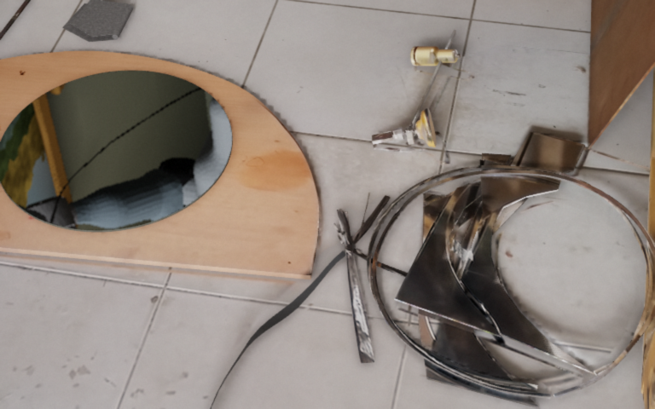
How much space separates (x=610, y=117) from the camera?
5.310ft

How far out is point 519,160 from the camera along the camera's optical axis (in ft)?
5.394

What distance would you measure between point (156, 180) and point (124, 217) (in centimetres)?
7.7

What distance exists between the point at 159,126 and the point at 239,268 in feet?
0.960

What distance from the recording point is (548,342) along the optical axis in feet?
4.673

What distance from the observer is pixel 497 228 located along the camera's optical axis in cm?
155.7

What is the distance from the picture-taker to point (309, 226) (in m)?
1.566

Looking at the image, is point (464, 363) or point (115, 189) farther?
point (115, 189)

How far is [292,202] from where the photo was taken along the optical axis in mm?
1596

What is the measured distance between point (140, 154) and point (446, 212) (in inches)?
16.81

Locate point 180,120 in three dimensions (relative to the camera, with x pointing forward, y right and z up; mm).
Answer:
(1710, -207, 118)

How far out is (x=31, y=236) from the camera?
1565mm

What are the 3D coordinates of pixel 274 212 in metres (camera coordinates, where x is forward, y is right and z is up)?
(1.584, -0.069, -0.011)

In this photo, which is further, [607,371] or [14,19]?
[14,19]

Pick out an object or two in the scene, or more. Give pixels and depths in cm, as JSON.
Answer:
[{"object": "dark angular offcut", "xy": [424, 284], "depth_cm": 149.1}, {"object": "half round wooden board", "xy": [260, 192], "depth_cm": 161.1}, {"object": "round mirror", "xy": [78, 145], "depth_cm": 167.9}, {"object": "thin dark ring", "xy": [371, 242], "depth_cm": 154.5}]

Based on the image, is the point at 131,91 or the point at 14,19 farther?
the point at 14,19

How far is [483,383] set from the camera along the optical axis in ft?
4.548

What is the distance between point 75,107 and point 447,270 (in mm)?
599
